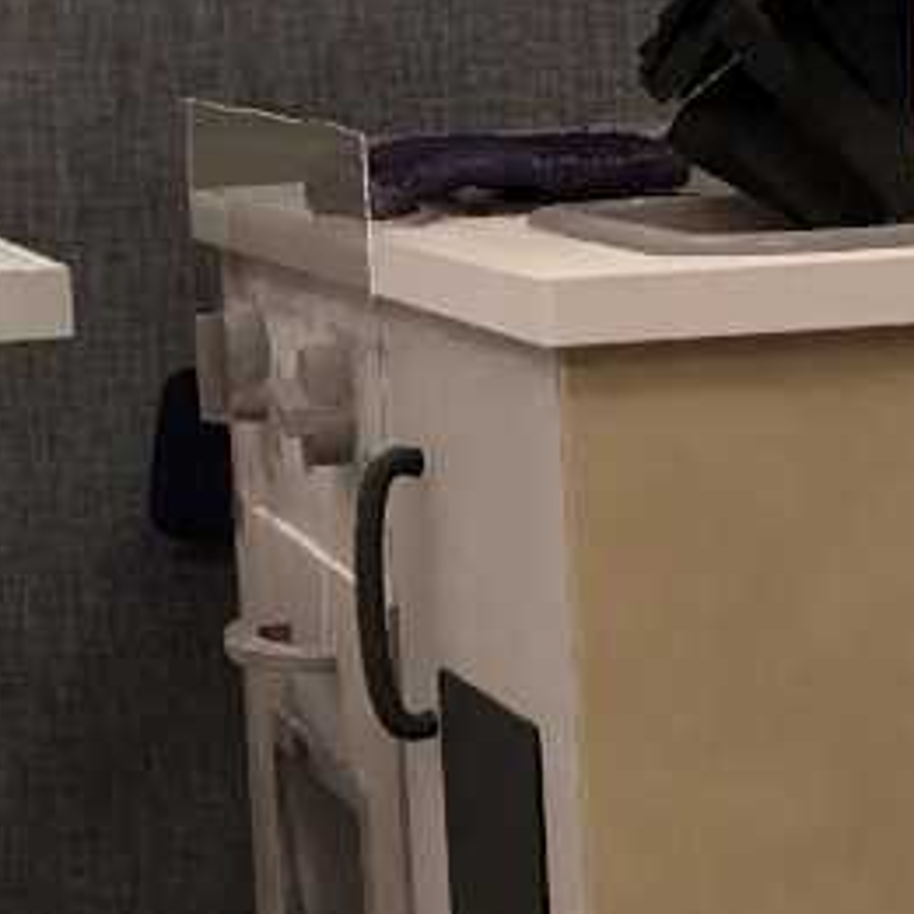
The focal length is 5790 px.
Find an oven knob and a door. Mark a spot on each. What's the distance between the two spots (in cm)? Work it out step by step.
Oven knob: pixel (320, 369), depth ~ 189.7 cm
Door: pixel (509, 800), depth ~ 167.1 cm
Gap across the image ~ 15.4 cm
Depth gap = 189.7 - 167.1 = 22.6 cm
Distance = sqrt(gap across the image**2 + depth gap**2) = sqrt(15.4**2 + 22.6**2) = 27.3 cm
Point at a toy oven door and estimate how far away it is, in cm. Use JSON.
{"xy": [292, 639], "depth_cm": 205.1}
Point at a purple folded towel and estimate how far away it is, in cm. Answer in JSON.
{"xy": [492, 159], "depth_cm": 185.5}
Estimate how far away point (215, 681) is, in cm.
228.7
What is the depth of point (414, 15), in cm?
227.1
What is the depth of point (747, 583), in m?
1.575
